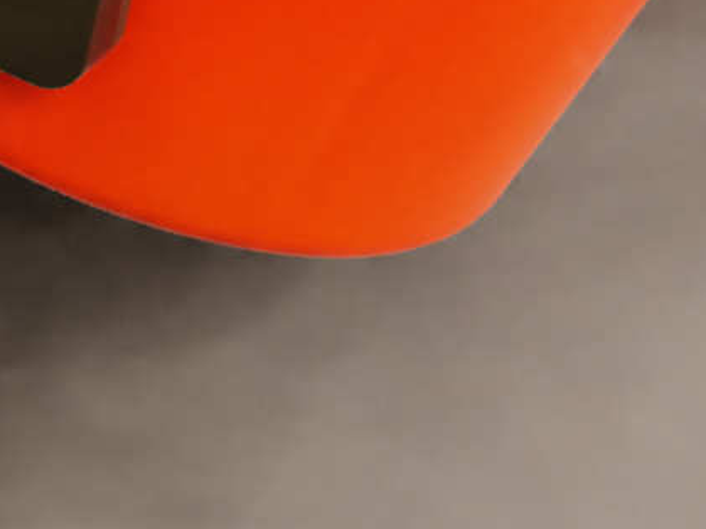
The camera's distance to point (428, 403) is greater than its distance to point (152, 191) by 0.046 m.
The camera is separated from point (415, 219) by 0.270 m.
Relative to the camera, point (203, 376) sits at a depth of 0.304 m.
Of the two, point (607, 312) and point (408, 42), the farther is point (607, 312).
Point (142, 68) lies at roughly 0.251 m from the camera.
